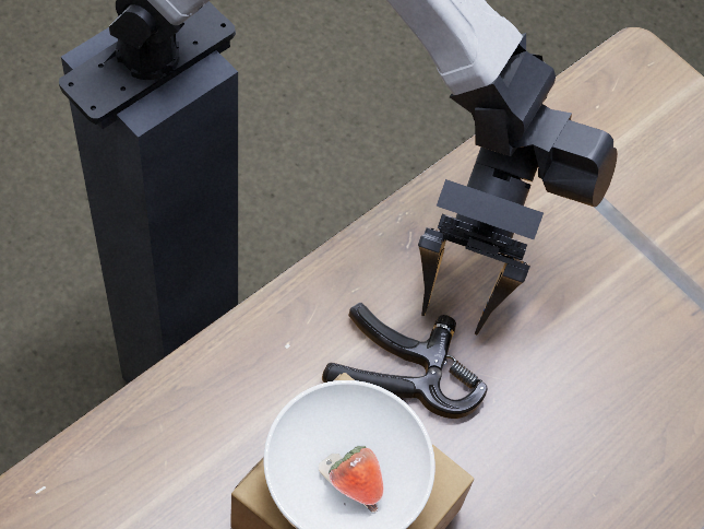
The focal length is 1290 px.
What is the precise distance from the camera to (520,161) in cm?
119.2

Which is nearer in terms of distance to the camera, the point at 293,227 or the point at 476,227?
the point at 476,227

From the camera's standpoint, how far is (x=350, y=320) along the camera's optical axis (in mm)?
1291

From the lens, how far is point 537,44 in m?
2.61

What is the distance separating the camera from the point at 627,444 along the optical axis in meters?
1.25

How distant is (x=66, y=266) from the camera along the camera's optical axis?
89.62 inches

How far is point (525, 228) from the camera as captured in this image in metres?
1.12

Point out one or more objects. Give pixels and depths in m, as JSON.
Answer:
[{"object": "white bowl", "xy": [296, 431], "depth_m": 1.092}, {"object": "strawberry", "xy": [362, 488], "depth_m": 1.056}, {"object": "black hand grip trainer", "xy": [434, 398], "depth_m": 1.236}]

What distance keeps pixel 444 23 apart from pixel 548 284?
0.35 metres

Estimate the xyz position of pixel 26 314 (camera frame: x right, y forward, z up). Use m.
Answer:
(-0.567, 2.224, -0.086)

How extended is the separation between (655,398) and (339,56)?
1.43 meters

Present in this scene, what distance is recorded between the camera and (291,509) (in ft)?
3.45

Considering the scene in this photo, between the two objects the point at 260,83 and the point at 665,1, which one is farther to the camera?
the point at 665,1

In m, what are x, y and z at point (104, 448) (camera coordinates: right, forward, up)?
(-0.234, 1.204, -0.174)

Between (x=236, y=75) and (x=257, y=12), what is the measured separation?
3.911 ft

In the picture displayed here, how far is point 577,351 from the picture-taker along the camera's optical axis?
1294 mm

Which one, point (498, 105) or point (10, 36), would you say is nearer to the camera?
point (498, 105)

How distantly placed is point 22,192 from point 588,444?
1.41 metres
